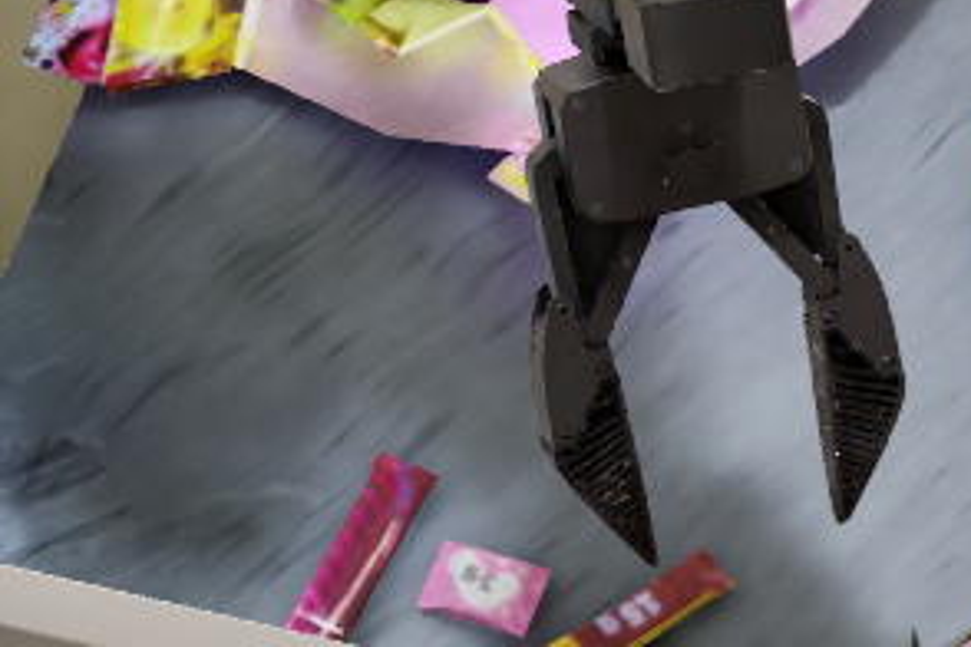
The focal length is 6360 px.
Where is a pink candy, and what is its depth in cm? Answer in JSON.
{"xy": [503, 605], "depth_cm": 224.5}
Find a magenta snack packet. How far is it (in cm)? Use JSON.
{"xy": [381, 523], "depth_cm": 226.0}
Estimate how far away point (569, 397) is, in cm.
207.8
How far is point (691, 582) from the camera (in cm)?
226.1
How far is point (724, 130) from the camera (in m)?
2.07
